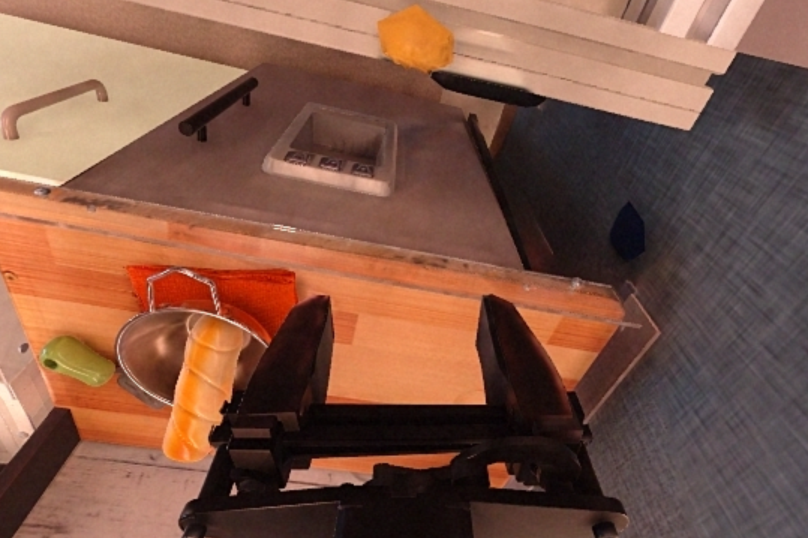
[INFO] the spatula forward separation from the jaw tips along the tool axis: 7.0 cm
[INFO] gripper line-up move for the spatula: 22.2 cm left and 10.8 cm down
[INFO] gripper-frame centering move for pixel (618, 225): 17.7 cm right and 6.9 cm down
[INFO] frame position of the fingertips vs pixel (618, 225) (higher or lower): lower
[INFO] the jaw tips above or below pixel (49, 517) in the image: above
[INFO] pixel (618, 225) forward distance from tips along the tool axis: 18.0 cm
